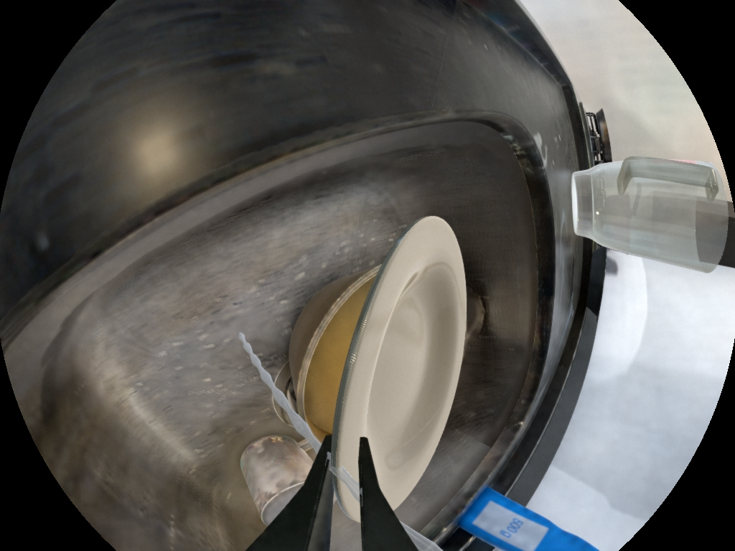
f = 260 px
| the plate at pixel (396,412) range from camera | 175 mm |
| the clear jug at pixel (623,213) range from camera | 195 mm |
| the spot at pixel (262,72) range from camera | 35 mm |
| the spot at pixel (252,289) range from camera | 207 mm |
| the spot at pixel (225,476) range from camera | 193 mm |
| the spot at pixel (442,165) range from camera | 216 mm |
